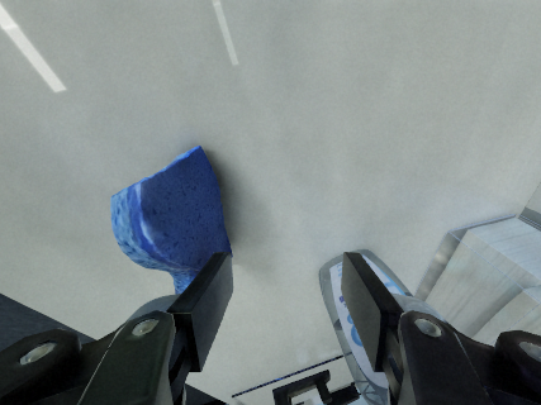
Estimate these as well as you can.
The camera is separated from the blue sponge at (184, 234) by 4.4 inches.
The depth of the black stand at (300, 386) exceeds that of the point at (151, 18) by 13.3 inches.
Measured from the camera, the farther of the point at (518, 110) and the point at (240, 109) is the point at (518, 110).
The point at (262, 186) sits 6.7 inches from the camera.
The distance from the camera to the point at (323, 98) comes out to 5.4 inches.
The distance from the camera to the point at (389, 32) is 4.8 inches.
